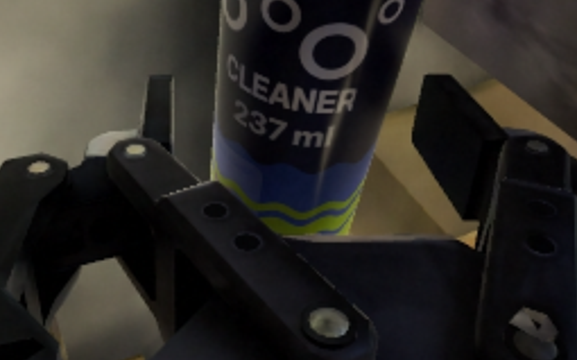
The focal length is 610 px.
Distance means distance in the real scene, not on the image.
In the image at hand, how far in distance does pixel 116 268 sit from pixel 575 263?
0.613ft

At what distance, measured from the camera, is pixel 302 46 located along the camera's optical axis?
0.142m

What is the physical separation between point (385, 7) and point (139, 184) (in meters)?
0.069

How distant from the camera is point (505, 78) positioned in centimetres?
20.6

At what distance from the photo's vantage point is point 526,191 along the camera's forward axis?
0.109 meters

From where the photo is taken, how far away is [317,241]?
105 millimetres

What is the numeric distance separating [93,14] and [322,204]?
0.085m

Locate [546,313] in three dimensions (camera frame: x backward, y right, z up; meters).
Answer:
(-0.086, 0.032, -0.017)

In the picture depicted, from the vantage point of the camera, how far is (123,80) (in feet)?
0.583

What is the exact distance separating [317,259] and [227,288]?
2.0cm

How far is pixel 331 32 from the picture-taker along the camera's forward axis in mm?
138

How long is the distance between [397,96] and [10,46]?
0.520ft

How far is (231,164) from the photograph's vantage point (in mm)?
181

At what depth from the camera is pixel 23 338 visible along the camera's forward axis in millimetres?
76

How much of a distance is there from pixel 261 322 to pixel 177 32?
0.384 ft

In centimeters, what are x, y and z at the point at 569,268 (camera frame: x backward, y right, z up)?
(-9.4, 3.8, -1.2)

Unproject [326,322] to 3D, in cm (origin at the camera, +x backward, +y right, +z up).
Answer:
(-7.7, 0.4, -1.7)

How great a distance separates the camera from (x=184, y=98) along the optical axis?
0.645ft

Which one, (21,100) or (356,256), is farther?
(21,100)
